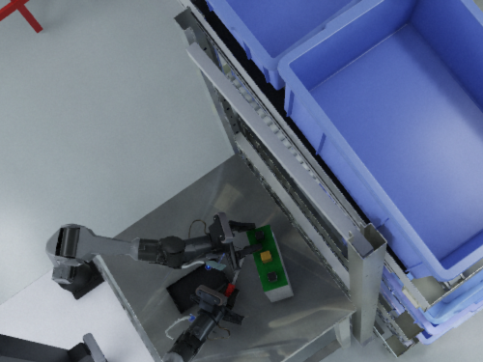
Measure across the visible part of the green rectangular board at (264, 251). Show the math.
Real span ≈ 17.3 cm
Endpoints: (257, 227), (276, 288)
Span in pixels = sqrt((276 - 257)^2 + (288 - 227)^2) = 64 px
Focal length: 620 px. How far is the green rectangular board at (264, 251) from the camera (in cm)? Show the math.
Depth = focal length * real span / span in pixels = 620 * 17.3 / 64 = 167.6 cm
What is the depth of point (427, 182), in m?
1.230
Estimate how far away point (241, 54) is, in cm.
135.6
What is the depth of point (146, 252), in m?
1.523
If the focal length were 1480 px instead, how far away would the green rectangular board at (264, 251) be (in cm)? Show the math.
Depth = focal length * real span / span in pixels = 1480 * 17.3 / 64 = 400.1 cm
